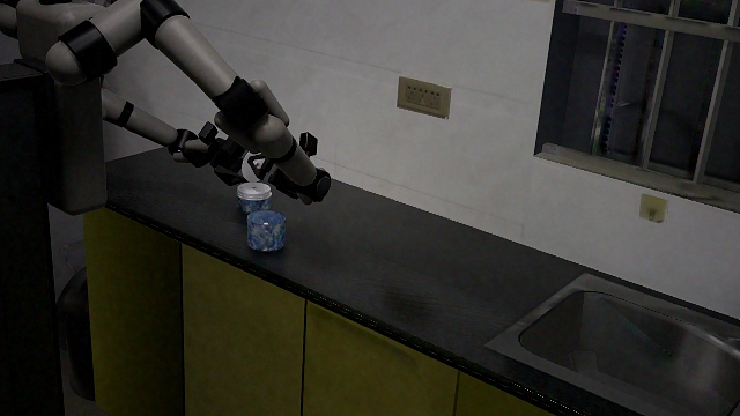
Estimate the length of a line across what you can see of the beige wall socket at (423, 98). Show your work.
Real size ~ 8.2 cm
Edges: (420, 113), (427, 82)
Apparent size = sqrt((427 - 420)**2 + (113 - 82)**2) = 32 px
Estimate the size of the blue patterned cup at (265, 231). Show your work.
Real size ~ 8.6 cm
Edges: (247, 231), (285, 231)
Apparent size = 285 - 247 = 38 px
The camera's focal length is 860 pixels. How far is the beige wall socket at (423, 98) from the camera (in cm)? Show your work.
Depth = focal length * real size / apparent size = 860 * 8.2 / 32 = 220.4 cm
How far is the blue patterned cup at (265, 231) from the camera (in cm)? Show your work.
Depth = focal length * real size / apparent size = 860 * 8.6 / 38 = 194.6 cm
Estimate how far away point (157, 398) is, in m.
2.376
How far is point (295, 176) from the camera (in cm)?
170.6
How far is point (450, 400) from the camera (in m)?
1.697
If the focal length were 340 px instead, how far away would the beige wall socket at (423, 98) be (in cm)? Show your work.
Depth = focal length * real size / apparent size = 340 * 8.2 / 32 = 87.1 cm
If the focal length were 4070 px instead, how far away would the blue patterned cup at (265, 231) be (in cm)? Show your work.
Depth = focal length * real size / apparent size = 4070 * 8.6 / 38 = 921.1 cm
